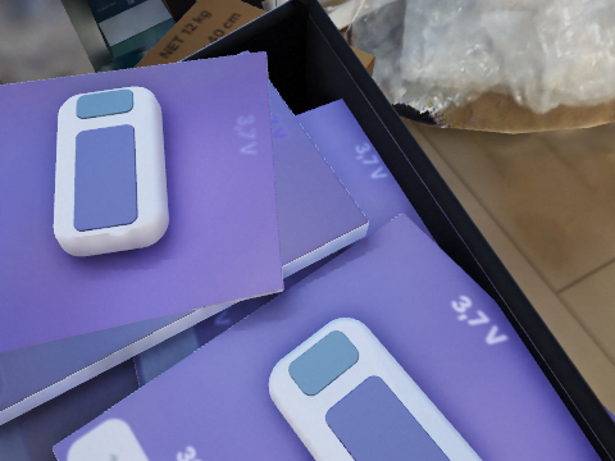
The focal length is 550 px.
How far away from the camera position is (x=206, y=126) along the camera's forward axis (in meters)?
0.280

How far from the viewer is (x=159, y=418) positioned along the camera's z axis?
0.741ft

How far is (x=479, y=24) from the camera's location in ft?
3.754

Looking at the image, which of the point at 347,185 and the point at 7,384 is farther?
the point at 347,185

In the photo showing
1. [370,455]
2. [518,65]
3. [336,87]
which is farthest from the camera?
[518,65]

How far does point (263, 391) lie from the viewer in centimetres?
23.1

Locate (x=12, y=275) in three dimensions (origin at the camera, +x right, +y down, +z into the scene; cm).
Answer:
(-13.5, 2.1, 24.2)

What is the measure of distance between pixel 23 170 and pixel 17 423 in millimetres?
122

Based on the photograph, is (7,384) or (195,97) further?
(195,97)

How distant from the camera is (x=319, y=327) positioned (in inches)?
9.60

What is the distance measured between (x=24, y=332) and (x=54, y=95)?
0.434 ft

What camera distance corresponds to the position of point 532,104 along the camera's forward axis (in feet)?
3.676

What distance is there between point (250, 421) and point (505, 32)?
3.555ft

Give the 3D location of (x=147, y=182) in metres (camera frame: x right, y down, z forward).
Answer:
(-0.074, -0.022, 0.248)

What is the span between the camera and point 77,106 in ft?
0.875

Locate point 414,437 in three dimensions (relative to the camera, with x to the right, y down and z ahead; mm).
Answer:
(41, 80, 215)

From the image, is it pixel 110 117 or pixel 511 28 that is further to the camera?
pixel 511 28

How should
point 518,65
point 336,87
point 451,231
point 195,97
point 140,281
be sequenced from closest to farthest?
point 140,281 → point 451,231 → point 195,97 → point 336,87 → point 518,65

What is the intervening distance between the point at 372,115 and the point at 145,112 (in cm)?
11.8

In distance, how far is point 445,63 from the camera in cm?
113.6

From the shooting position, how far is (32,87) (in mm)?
291

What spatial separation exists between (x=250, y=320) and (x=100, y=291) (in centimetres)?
6.8

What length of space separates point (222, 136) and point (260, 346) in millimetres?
108
